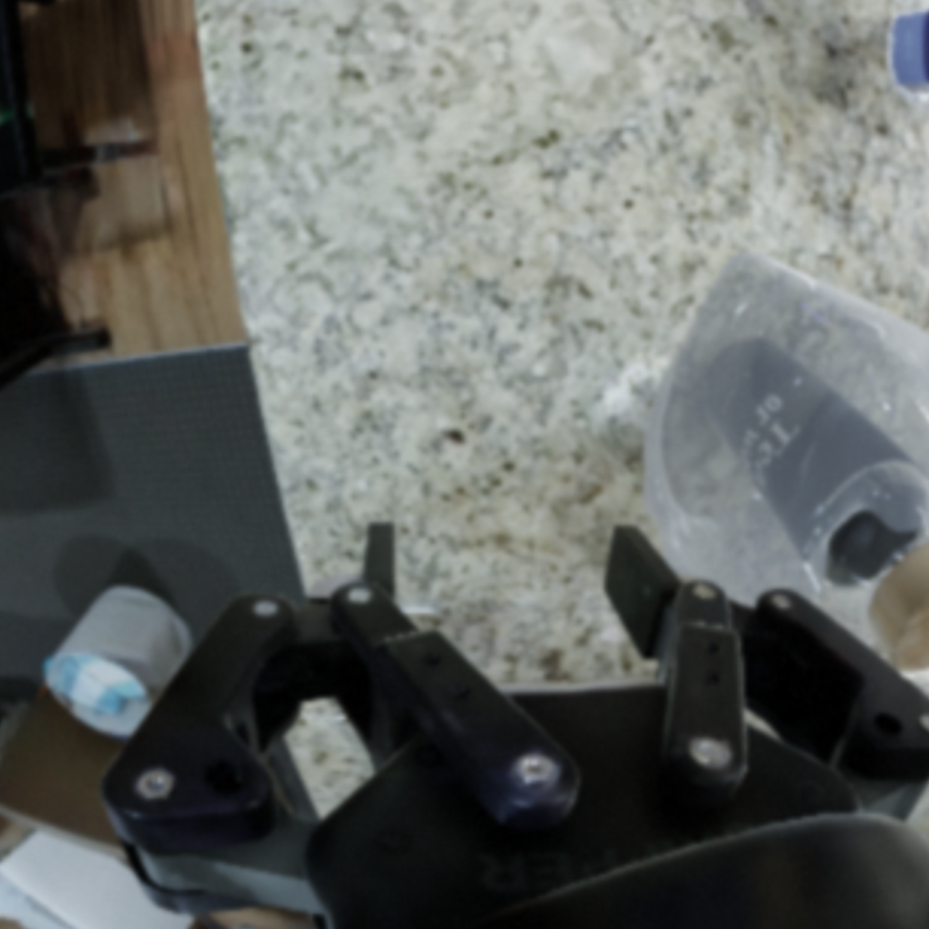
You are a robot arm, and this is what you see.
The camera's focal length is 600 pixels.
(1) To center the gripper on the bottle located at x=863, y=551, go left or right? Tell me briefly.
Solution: From what I can see, right.
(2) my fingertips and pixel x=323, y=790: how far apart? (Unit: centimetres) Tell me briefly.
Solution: 36.8 cm, roughly.
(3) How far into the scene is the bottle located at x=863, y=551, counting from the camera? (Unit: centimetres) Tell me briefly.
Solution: Approximately 18.2 cm.
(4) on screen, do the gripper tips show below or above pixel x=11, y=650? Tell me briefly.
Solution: The gripper tips appear above pixel x=11, y=650 in the image.
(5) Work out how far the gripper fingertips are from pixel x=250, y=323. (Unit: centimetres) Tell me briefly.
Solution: Estimated at 26.7 cm.
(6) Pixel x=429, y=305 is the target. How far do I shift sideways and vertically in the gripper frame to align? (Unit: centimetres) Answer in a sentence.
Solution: It's 1.0 cm to the left and 5.8 cm up.
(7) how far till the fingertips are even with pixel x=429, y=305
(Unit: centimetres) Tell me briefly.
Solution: Approx. 21.3 cm.
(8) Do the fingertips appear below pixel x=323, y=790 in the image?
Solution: No.
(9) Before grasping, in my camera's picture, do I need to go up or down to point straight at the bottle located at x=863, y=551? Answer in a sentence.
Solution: Nudge it down.
